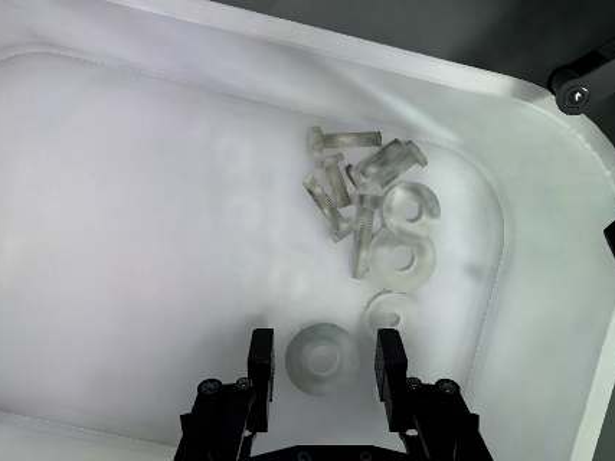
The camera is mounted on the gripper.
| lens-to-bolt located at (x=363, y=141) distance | 18.3 cm |
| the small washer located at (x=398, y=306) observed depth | 19.2 cm |
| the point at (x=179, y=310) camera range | 19.5 cm |
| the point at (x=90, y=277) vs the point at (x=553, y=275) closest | The point at (x=553, y=275) |
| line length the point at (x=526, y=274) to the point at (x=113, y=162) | 15.6 cm |
